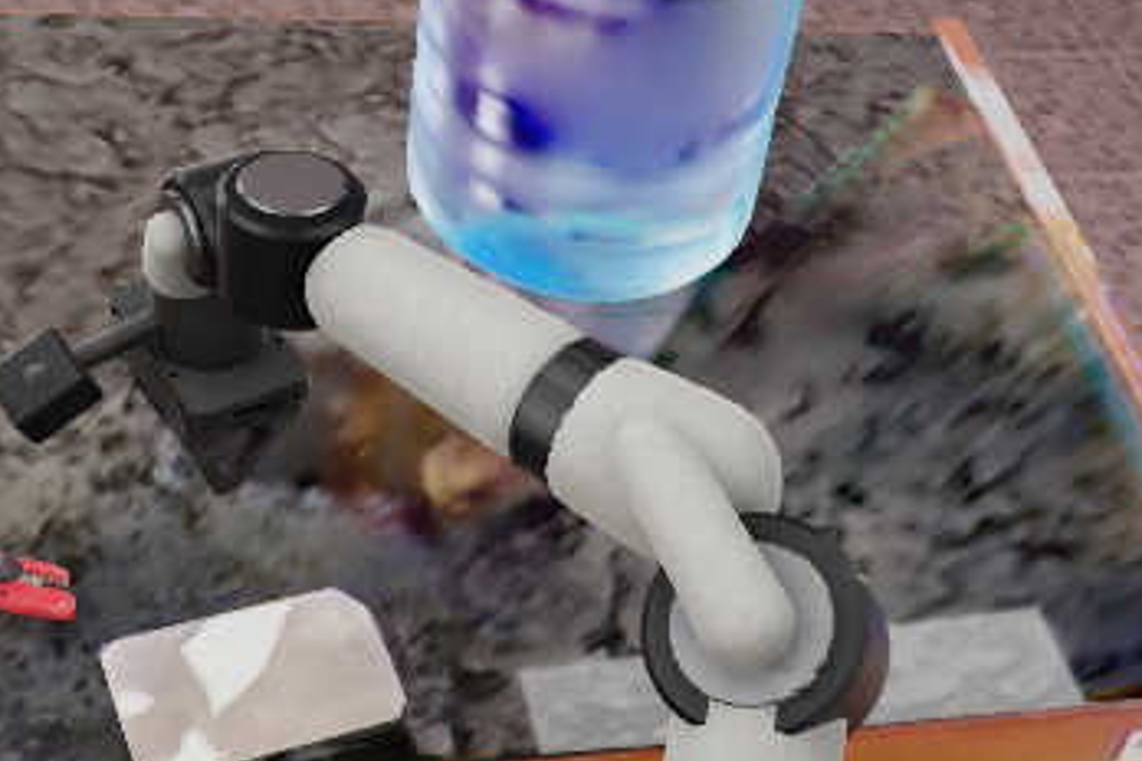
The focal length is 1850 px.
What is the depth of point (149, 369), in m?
0.941
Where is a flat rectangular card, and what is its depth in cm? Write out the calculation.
Location: (241, 706)
Opposite edges: (118, 718), (383, 644)
Size in pixels = √((383 - 118)² + (718 - 644)²) = 275 px
True size ≈ 15.2 cm
Distance from the camera = focal length × true size / size in pixels = 1850 × 15.2 / 275 = 102.3 cm
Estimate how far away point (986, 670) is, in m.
1.147
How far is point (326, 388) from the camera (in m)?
1.215
